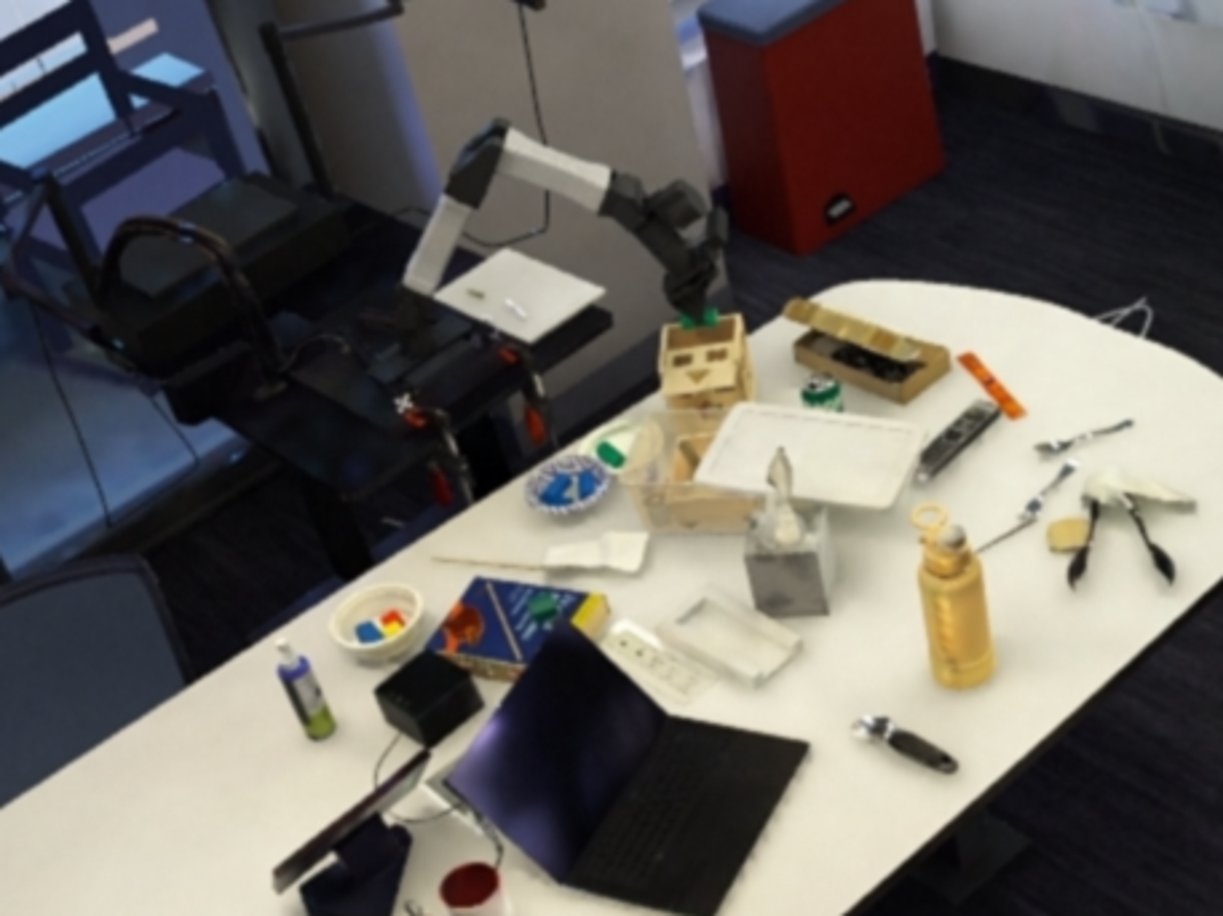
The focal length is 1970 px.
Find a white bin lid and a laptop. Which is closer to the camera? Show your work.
White bin lid: at (828, 448), depth ~ 309.7 cm
Laptop: at (606, 802), depth ~ 278.4 cm
Compare the depths: 278.4 < 309.7
Closer to the camera: laptop
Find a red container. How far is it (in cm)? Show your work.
Pixel: (796, 62)
Endpoints: (717, 111), (928, 71)
Span in pixels = sqrt((928 - 717)**2 + (111 - 71)**2) = 215 px
Real span ~ 56.9 cm
Distance from the camera = focal length * real span / span in pixels = 1970 * 56.9 / 215 = 521.4 cm
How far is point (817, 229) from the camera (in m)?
5.16
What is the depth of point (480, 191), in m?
3.18
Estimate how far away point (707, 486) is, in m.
3.10
